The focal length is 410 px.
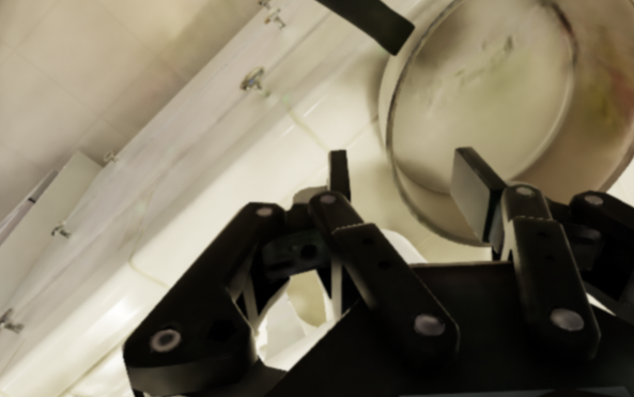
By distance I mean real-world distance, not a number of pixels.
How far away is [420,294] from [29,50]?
1250 mm

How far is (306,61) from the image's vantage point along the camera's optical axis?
1.208ft

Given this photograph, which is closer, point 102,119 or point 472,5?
point 472,5

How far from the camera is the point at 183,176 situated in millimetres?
413

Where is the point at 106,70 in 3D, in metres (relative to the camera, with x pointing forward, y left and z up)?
(1.078, 0.535, 0.328)

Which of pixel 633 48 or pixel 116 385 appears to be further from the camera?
pixel 116 385

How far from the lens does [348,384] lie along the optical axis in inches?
2.85

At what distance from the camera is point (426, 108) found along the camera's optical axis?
272 mm

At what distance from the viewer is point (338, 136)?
27.5cm

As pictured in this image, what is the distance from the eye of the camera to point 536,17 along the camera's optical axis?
25.4 centimetres

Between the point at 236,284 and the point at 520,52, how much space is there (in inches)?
9.96

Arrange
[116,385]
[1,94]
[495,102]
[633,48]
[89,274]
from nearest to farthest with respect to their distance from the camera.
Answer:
[633,48]
[495,102]
[116,385]
[89,274]
[1,94]

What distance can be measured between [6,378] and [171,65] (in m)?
0.916

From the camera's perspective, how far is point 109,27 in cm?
103.3

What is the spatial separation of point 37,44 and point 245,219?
46.70 inches

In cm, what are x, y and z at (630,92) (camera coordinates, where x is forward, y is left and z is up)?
(23.7, -18.8, 6.4)

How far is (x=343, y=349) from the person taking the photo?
8.0 cm

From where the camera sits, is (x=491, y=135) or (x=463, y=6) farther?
(x=491, y=135)

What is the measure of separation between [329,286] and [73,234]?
67.5 centimetres

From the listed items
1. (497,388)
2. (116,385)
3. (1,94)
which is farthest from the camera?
(1,94)

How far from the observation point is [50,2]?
0.992m

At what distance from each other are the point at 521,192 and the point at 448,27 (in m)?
0.166

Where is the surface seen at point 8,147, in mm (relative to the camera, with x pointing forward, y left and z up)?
(1135, 814, 136)
